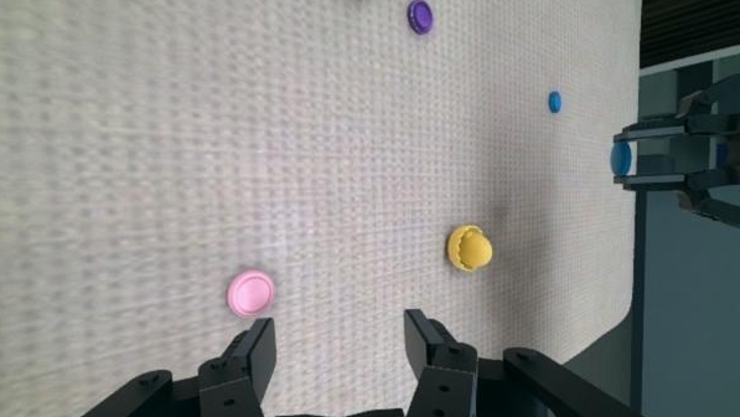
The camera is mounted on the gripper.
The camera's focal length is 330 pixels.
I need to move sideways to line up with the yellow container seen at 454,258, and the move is 116 mm to the right.
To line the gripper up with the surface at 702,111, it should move 270 mm to the right and 125 mm up.
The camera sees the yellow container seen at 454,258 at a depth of 330 mm.
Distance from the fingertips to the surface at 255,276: 92 mm.
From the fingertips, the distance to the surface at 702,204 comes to 293 mm.
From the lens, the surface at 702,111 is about 245 mm away.
